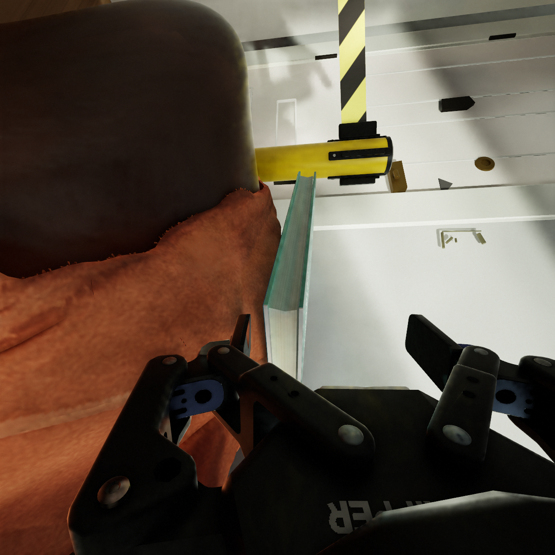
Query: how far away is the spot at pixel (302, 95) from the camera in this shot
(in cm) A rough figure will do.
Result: 124 cm
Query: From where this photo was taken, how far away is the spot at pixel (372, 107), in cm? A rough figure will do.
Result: 116 cm
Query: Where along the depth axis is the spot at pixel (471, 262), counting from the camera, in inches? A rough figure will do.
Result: 34 in
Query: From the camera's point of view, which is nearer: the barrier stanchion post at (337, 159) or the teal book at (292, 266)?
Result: the teal book
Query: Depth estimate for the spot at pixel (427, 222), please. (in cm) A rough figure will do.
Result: 91 cm
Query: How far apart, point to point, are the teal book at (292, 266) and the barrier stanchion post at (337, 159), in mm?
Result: 392 mm
